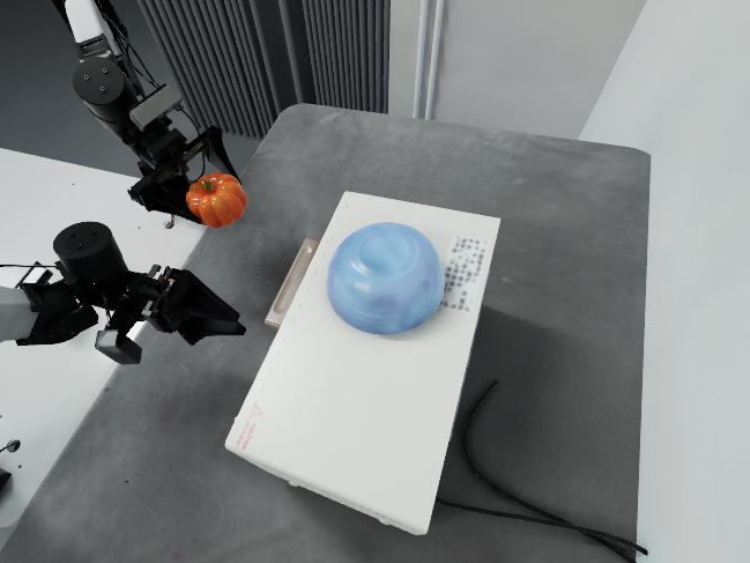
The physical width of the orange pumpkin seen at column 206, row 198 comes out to 7.8 centimeters.
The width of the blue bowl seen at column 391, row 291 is 12.5 centimeters.
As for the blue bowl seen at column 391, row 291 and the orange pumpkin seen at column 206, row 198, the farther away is the orange pumpkin.
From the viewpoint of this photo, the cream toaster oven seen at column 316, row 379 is 41.1 centimeters away.
